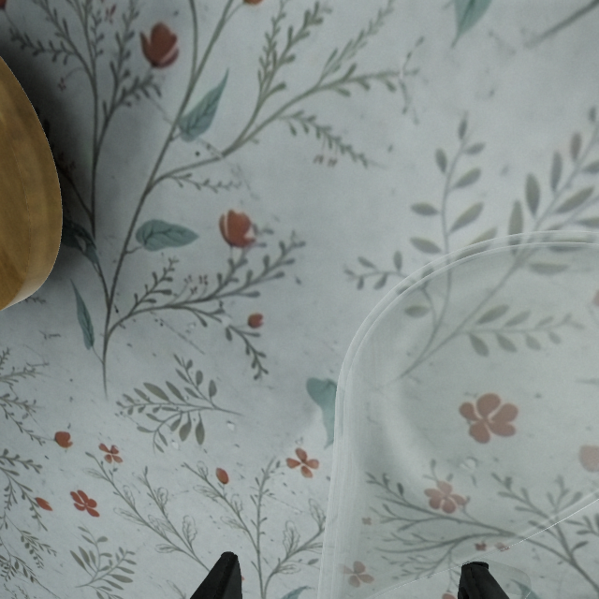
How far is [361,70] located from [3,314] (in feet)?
0.564

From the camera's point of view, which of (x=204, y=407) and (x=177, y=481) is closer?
(x=204, y=407)

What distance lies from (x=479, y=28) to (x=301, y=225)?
0.207ft

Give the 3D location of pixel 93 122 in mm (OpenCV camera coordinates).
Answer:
(-63, -54, 148)

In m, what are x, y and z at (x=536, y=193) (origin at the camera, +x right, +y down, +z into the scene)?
(0.056, -0.025, 0.114)

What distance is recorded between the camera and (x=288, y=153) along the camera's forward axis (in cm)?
13.1

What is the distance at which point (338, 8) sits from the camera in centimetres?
11.3

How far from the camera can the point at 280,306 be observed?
151 mm

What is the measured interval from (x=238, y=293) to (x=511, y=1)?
0.103 m

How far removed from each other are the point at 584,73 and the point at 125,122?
0.120 meters

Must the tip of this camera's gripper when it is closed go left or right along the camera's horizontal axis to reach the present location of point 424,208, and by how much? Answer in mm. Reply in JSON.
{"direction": "right", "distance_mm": 23}

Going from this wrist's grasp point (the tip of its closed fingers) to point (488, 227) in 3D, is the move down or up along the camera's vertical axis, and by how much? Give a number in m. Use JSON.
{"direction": "up", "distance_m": 0.073}

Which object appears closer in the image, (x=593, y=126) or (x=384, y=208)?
(x=593, y=126)

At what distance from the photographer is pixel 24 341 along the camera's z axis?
0.661 feet

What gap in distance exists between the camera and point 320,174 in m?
0.130

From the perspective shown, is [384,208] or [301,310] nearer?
[384,208]

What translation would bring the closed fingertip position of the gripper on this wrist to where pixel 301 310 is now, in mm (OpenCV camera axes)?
(-8, -52, 57)

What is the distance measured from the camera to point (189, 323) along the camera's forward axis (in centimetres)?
16.7

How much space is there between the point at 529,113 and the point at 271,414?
0.395 feet

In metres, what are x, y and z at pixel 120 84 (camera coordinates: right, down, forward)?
(-0.052, -0.062, 0.139)

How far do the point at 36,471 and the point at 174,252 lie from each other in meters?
0.158

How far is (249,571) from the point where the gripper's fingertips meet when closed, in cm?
14.1

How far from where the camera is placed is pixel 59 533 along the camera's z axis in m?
0.257

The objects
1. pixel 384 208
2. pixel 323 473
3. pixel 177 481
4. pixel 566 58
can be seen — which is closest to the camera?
pixel 566 58

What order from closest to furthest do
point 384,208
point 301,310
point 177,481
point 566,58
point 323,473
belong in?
point 566,58, point 384,208, point 301,310, point 323,473, point 177,481

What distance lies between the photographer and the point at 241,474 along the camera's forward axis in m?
0.189

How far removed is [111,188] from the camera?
15.5 centimetres
